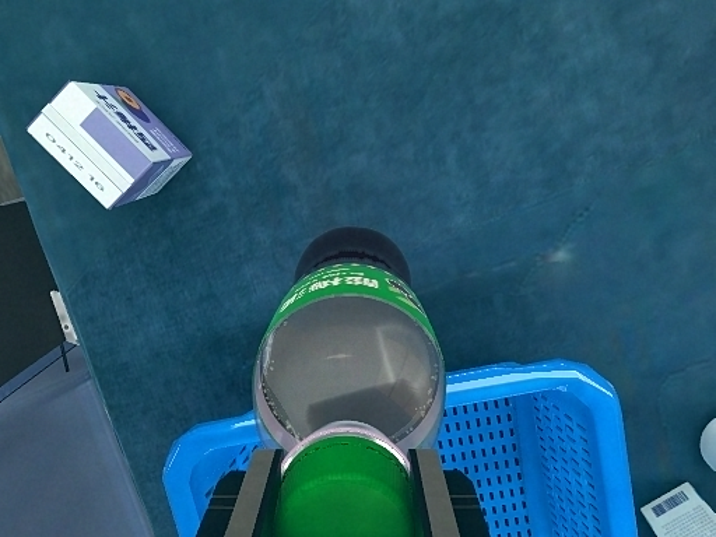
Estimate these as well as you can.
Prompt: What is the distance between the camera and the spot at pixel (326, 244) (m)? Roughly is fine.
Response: Relative to the camera, the spot at pixel (326, 244) sits at a depth of 0.33 meters.

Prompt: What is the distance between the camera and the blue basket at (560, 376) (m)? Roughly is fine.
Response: Relative to the camera, the blue basket at (560, 376) sits at a depth of 0.37 meters.

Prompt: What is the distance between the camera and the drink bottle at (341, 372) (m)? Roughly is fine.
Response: Relative to the camera, the drink bottle at (341, 372) sits at a depth of 0.18 meters.

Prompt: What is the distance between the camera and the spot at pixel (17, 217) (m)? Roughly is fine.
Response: Relative to the camera, the spot at pixel (17, 217) sits at a depth of 0.63 meters.

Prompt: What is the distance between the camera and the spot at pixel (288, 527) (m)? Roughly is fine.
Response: Relative to the camera, the spot at pixel (288, 527) sits at a depth of 0.14 meters.

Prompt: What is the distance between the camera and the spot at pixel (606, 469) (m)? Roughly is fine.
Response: Relative to the camera, the spot at pixel (606, 469) sits at a depth of 0.39 meters.

